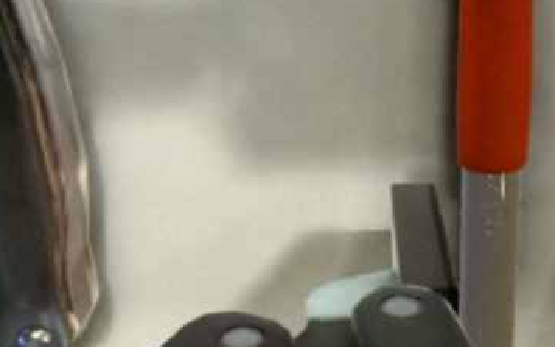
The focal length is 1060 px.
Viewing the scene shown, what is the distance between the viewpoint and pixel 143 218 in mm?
188

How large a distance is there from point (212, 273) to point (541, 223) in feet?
0.19

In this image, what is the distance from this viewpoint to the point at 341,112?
0.587 feet

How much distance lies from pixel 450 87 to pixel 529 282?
3.9 cm

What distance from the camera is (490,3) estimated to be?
160 millimetres

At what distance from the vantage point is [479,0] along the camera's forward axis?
160mm

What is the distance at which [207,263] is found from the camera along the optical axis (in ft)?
0.62

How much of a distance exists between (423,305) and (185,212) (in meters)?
0.07

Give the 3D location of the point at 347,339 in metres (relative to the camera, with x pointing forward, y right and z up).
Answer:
(0.126, 0.008, -0.020)

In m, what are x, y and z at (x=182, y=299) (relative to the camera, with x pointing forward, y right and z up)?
(0.193, -0.017, -0.023)

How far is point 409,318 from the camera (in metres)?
0.12

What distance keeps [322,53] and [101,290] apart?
6.0 cm

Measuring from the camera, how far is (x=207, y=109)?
180 mm

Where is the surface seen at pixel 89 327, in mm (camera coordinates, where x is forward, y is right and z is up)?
(196, -35, -29)

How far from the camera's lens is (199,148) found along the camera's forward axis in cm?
18.2

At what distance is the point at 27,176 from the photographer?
16.5cm
